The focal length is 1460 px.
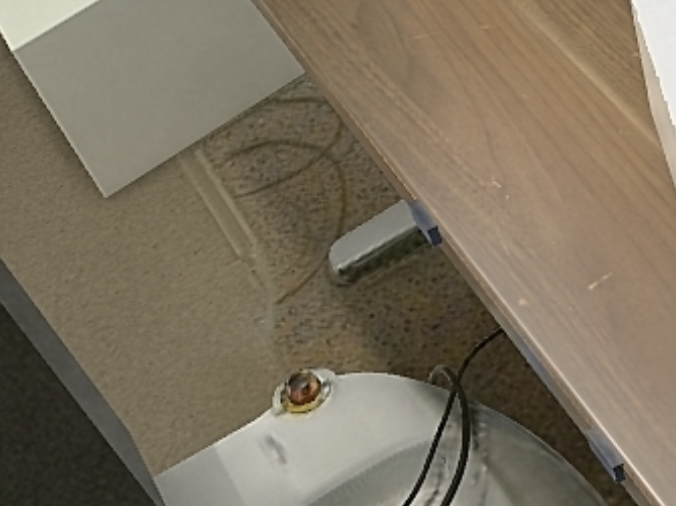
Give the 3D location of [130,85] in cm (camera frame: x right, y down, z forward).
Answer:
(-28.3, -22.9, 206.1)

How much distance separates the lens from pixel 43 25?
6.430ft

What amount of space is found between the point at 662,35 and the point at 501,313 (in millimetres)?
143

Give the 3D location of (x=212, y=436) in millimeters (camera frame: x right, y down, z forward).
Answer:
(-152, 225, 1805)

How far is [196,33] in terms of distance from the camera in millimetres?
2066

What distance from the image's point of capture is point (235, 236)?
2.02m

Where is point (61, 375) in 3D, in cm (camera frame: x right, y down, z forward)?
(-20.3, 9.2, 110.9)

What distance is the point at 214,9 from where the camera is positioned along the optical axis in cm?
205.8

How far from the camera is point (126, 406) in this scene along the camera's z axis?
1.88 m

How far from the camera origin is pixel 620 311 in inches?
24.95

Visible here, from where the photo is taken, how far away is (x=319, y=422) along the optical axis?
1293 mm

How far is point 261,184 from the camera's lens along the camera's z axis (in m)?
2.07

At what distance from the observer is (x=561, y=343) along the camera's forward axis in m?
0.63
